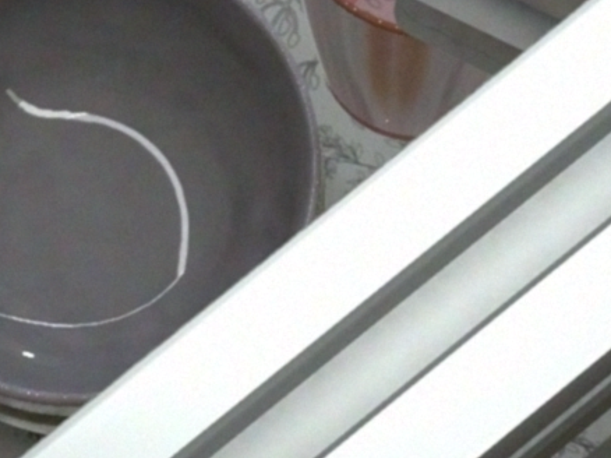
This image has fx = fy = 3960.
From where this photo was taken, how far away is the spot at pixel (200, 453)? Measure in meters.

0.40 m

Could you estimate how far the spot at pixel (130, 395) is from the camera? Measure in meters.

0.39 m

If I drew a straight line from the spot at pixel (28, 418) to the spot at pixel (62, 411), how long would it be? Measure in meters.

0.03 m

